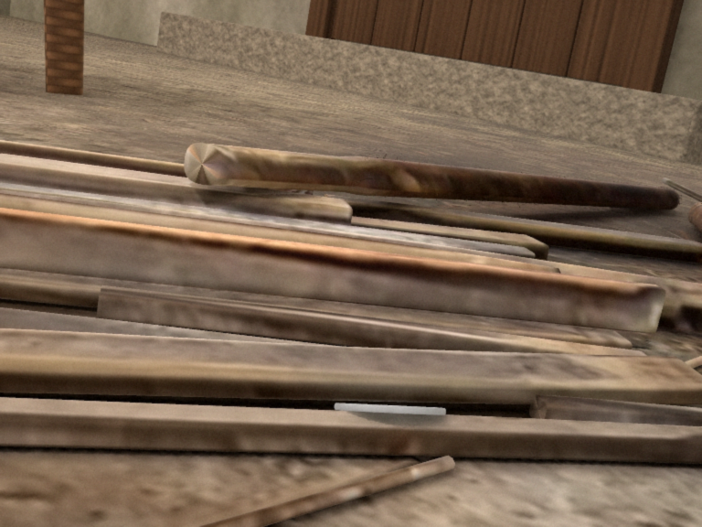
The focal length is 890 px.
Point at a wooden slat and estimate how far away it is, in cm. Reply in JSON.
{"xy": [104, 423], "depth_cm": 16.6}
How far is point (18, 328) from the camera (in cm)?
20.8
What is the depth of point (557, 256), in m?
0.45
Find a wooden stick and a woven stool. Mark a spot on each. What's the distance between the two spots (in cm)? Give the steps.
Wooden stick: at (387, 177), depth ≈ 41.7 cm
Woven stool: at (57, 59), depth ≈ 81.5 cm
Offset in the image plane ≈ 32.3 cm
Depth offset = 81.5 − 41.7 = 39.8 cm
Straight-line distance = √(offset in the image plane² + depth offset²) = √(32.3² + 39.8²) = 51.3 cm
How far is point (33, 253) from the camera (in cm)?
24.7
